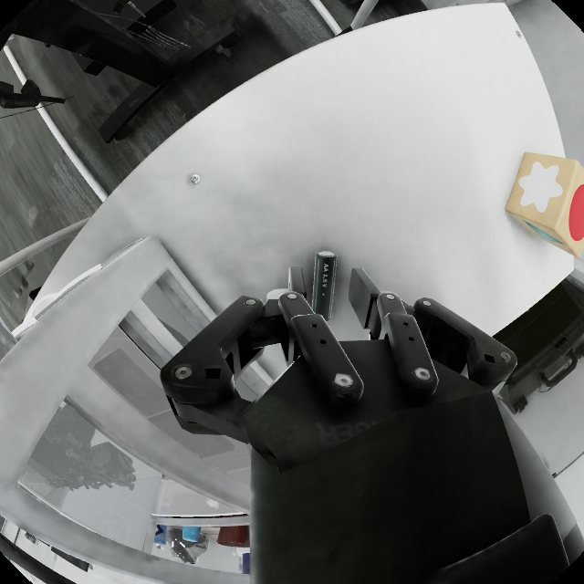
### how far forward along the gripper's axis is the spot at pixel (417, 57) relative to the finger tips
A rough figure will do. Don't use digits.
two centimetres

### how far do I still have to push forward to be even with the spot at pixel (256, 234)
A rough figure will do. Don't use digits.
two centimetres

### How far to the left or right of where the gripper is pointing is the spot at pixel (256, 234)? A rough figure will do. Don't use digits.
left four centimetres

### What distance is the spot at pixel (545, 258) from the robot's fingertips? A rough figure will do. Don't use digits.
twenty-four centimetres

### Lining up with the spot at pixel (417, 57) — what's the left/right and up/down move for the gripper? A rough figure will do. Don't use digits.
right six centimetres, then up sixteen centimetres

